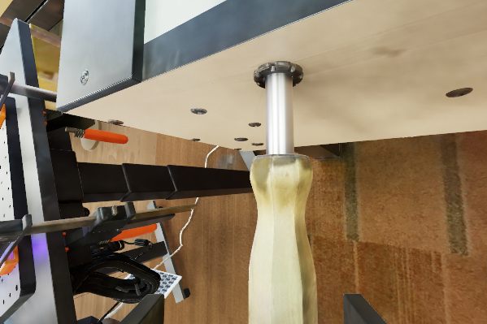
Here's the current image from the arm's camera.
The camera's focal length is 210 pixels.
- In the gripper's own frame, what is the left/right and up/down move toward point (95, 170)? Tell me briefly.
- Translate 31.0 centimetres left and 8.0 centimetres up.
- Measure how far point (23, 227) is from the gripper's fingertips. Tell me briefly.
- Estimated at 25.8 centimetres.
- How far is point (151, 17) displaced sideways from the gripper fingers? Tell me briefly.
- From here, 7.8 centimetres left.
- Would the gripper still be short of point (151, 17) after advancing 6 centimetres in the direction it points? Write 1 for yes and 0 for no.
- 0
